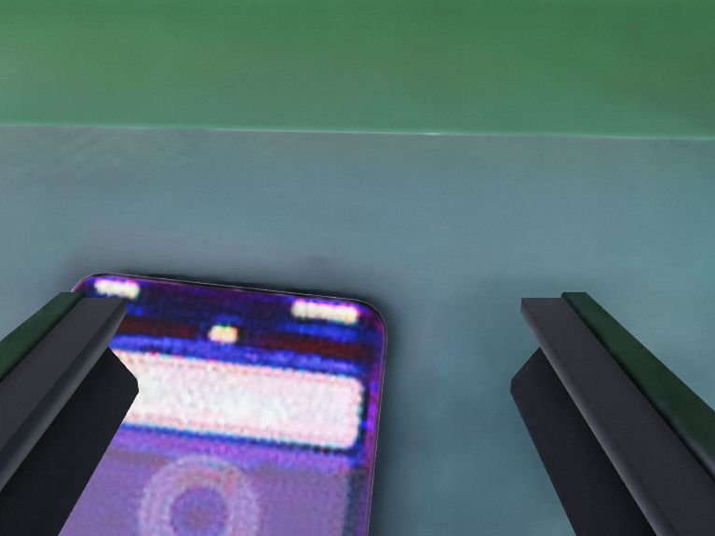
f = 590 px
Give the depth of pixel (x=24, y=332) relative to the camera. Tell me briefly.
Estimated at 9.1 cm.
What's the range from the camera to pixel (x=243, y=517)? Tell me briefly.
Approximately 13.7 cm.
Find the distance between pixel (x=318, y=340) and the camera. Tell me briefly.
Roughly 14.1 cm.
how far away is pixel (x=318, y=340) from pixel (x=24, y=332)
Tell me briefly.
I get 6.6 cm.
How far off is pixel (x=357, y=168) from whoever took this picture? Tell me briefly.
Its depth is about 15.7 cm.
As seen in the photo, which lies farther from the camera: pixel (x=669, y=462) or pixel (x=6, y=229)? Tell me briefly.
Pixel (x=6, y=229).
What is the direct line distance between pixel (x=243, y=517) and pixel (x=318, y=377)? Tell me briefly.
approx 3.7 cm
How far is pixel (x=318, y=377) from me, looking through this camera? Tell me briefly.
14.0 cm, roughly.
